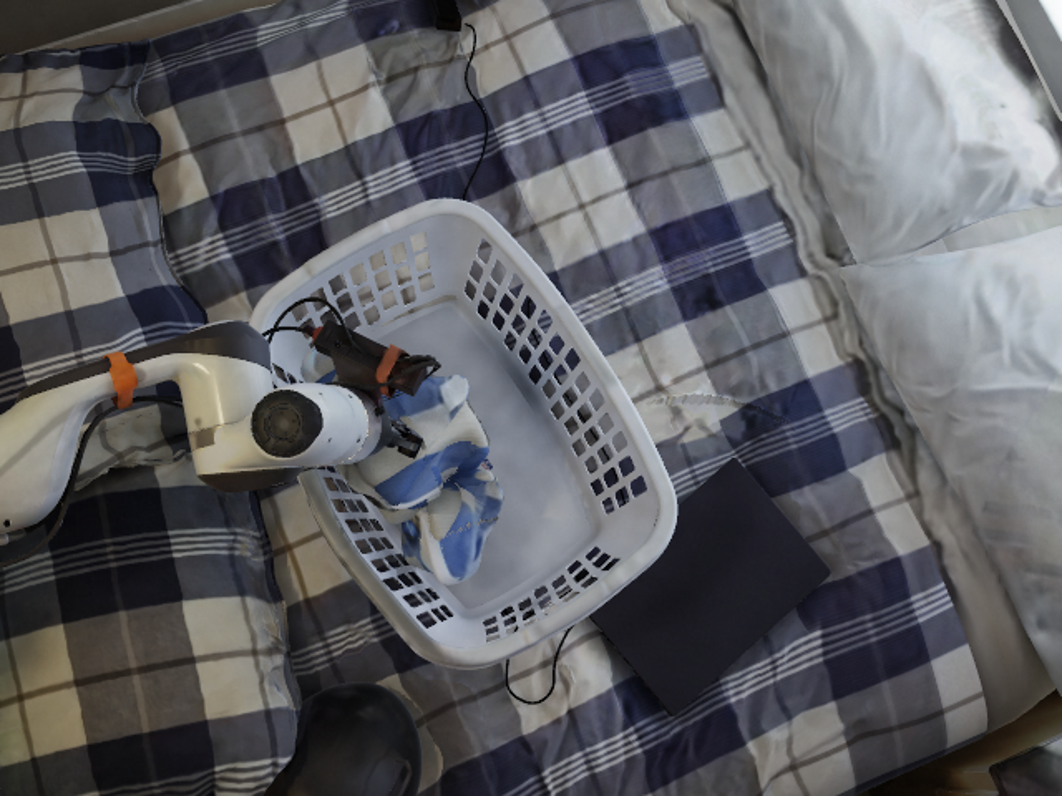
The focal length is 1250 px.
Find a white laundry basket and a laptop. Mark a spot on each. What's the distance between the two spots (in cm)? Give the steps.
White laundry basket: pixel (533, 448), depth ~ 193.0 cm
Laptop: pixel (704, 581), depth ~ 190.1 cm
Gap in the image plane ~ 32.8 cm
Depth gap = 193.0 - 190.1 = 2.9 cm
Distance = sqrt(gap in the image plane**2 + depth gap**2) = sqrt(32.8**2 + 2.9**2) = 32.9 cm
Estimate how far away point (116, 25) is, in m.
2.651
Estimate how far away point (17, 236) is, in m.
1.698
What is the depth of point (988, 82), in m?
2.064
